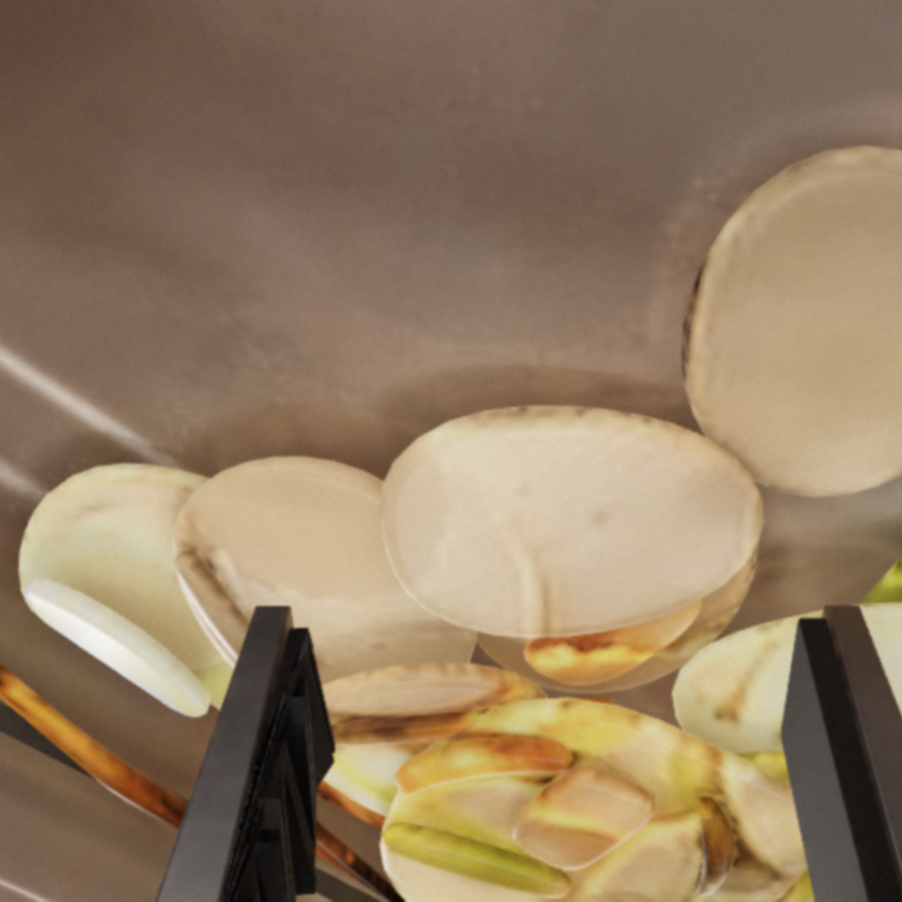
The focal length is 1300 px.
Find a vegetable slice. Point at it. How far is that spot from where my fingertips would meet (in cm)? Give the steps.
Where the fingertips would meet: at (556, 676), depth ≈ 14.8 cm
Vegetable slice: at (525, 556), depth ≈ 16.9 cm
Forward = object depth - fingertip depth = 16.9 - 14.8 = 2.1 cm
Right of the fingertips ≈ -0.4 cm
Down from the fingertips ≈ -1.2 cm
Straight-line distance = sqrt(forward^2 + right^2 + down^2) = sqrt(2.1^2 + (-0.4)^2 + (-1.2)^2) = 2.5 cm
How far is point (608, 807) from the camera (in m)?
0.183
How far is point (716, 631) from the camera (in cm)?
18.7
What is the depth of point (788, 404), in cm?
16.1
